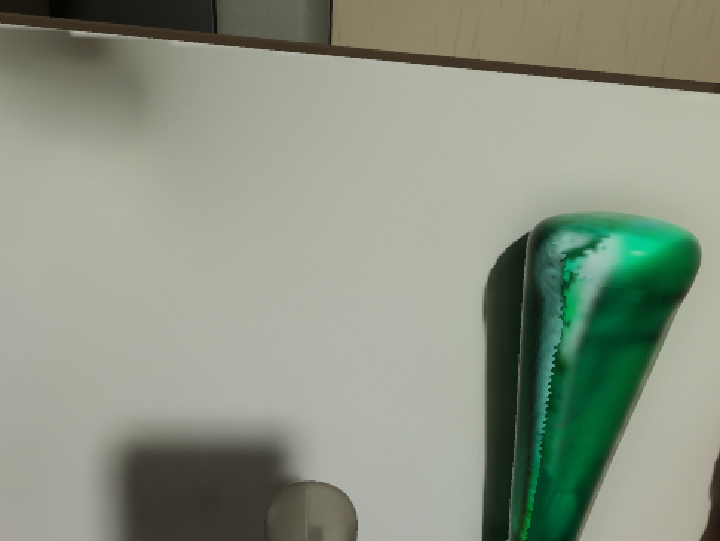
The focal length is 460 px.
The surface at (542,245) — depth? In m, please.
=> Approximately 0.087 m
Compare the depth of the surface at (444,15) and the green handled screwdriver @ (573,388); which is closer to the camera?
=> The green handled screwdriver @ (573,388)
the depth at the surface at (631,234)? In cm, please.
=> Approximately 8.0 cm
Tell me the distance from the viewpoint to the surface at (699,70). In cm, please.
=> Approximately 85.2 cm
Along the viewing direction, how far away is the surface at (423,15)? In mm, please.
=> Approximately 776 mm
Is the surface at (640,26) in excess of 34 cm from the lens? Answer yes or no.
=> Yes
